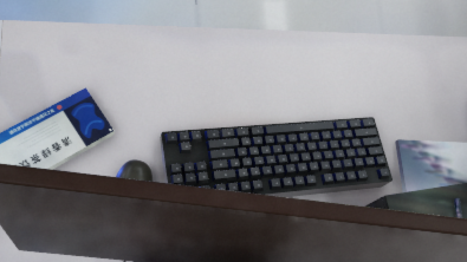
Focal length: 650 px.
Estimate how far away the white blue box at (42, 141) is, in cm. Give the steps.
Actual span ≈ 9.0 cm
Edge pixels: (30, 117), (56, 166)
Span in pixels = √((56 - 30)² + (166 - 117)²) = 55 px
Depth = focal length · actual span / span in pixels = 650 · 9.0 / 55 = 106.4 cm
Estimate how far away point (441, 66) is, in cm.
125.9
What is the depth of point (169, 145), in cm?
106.3
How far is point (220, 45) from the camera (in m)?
1.171
